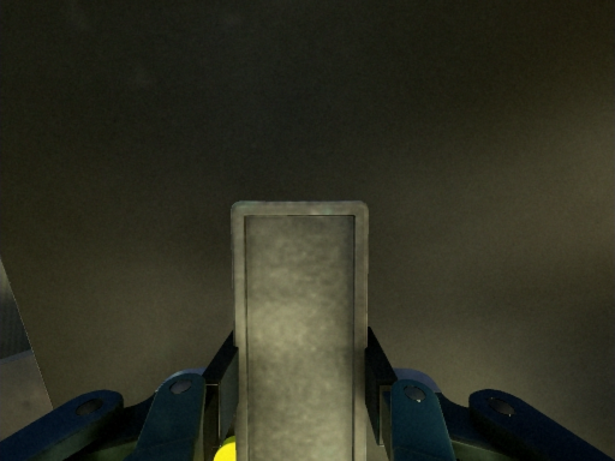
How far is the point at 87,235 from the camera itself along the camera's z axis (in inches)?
7.65

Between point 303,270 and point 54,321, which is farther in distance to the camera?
point 54,321

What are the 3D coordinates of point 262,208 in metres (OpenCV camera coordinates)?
(-0.016, -0.008, 0.087)

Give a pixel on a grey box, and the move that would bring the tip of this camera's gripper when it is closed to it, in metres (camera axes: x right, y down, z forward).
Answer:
(284, 243), offset (-0.006, -0.048, -0.022)

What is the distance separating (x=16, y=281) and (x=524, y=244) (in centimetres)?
40.5

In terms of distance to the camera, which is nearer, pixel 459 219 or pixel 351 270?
pixel 351 270

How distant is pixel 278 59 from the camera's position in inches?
7.49

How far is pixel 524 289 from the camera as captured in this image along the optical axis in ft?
0.64

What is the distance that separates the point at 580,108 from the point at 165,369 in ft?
1.27

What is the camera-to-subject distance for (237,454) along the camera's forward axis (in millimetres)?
92

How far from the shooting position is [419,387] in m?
0.07

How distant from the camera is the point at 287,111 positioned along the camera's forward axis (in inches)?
7.54

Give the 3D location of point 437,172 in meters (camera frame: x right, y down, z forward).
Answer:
(0.102, -0.046, 0.193)

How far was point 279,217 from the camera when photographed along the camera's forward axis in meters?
0.09

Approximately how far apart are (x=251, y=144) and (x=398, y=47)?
136mm

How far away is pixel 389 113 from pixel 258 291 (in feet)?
0.57

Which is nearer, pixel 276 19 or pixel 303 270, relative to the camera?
pixel 303 270

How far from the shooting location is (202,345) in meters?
0.20
